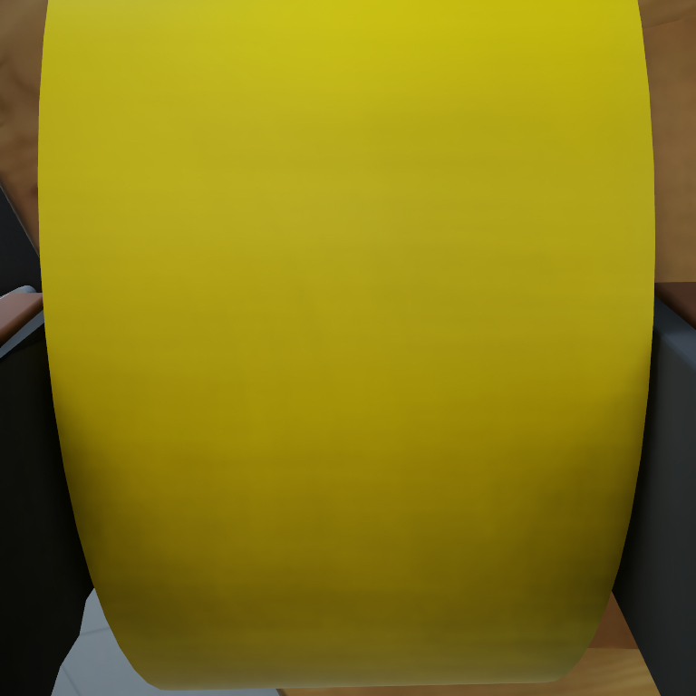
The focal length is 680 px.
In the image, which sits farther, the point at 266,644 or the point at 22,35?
the point at 22,35

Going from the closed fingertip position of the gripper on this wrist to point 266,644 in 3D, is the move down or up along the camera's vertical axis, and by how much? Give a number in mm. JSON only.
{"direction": "down", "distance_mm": 21}

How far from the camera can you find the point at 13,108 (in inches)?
12.08

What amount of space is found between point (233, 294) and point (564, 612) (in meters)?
0.041

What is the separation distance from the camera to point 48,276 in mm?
50

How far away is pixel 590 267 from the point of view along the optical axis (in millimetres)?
50

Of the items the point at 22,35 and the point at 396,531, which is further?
the point at 22,35

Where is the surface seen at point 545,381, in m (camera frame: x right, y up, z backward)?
(0.015, -0.002, -0.051)

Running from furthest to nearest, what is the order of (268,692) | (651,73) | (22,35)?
(268,692)
(22,35)
(651,73)

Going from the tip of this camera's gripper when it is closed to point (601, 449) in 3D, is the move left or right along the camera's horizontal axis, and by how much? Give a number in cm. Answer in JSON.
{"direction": "right", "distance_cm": 1.9}

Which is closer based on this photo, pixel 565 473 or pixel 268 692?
pixel 565 473

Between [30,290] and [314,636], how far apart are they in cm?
83.0

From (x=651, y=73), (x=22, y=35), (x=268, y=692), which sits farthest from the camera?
(x=268, y=692)

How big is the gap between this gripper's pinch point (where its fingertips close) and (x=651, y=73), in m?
0.142

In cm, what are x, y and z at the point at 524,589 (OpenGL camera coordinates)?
(1.5, -2.1, -5.9)

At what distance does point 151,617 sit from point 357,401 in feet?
0.094

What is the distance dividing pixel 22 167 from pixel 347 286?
314 millimetres

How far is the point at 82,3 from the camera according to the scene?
5.2cm

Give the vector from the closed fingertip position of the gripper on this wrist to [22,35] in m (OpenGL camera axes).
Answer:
(-0.141, 0.142, -0.231)

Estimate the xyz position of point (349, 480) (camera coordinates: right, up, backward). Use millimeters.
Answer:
(0, -10, -54)

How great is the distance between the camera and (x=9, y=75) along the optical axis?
302mm

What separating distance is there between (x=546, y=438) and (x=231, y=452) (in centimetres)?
2.4

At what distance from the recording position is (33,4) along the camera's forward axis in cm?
29.0

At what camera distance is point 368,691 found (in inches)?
14.62

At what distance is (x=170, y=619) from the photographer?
0.061 metres

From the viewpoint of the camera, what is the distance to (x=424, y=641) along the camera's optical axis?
6.5cm
